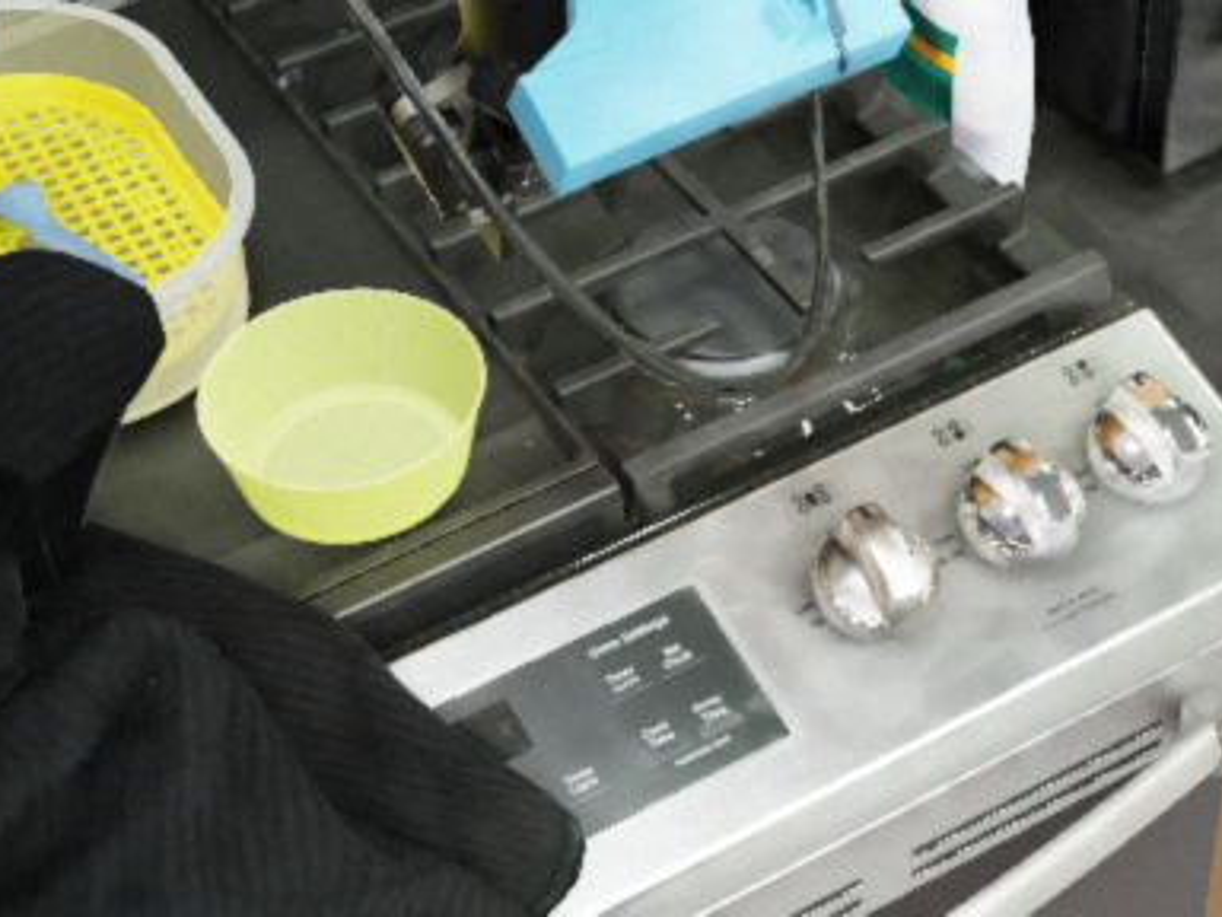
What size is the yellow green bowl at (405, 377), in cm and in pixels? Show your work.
Actual size ≈ 11.8 cm
Edge pixels: (197, 417), (476, 417)
Apparent size = 476 - 197 = 279 px
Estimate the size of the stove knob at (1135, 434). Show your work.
Actual size ≈ 5.2 cm
Edge pixels: (1101, 406), (1196, 485)
Apparent size = √((1196 - 1101)² + (485 - 406)²) = 124 px
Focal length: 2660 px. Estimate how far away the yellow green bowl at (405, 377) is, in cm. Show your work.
Distance from the camera = focal length · actual size / apparent size = 2660 · 11.8 / 279 = 112.5 cm
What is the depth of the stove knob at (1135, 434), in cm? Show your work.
Distance from the camera = focal length · actual size / apparent size = 2660 · 5.2 / 124 = 111.5 cm
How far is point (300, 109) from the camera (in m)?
1.291
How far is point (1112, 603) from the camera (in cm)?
111.0
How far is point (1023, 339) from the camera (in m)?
1.183
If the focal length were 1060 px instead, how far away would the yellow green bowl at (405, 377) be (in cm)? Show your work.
Distance from the camera = focal length · actual size / apparent size = 1060 · 11.8 / 279 = 44.8 cm
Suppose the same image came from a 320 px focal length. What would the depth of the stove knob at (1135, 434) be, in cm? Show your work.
Distance from the camera = focal length · actual size / apparent size = 320 · 5.2 / 124 = 13.4 cm
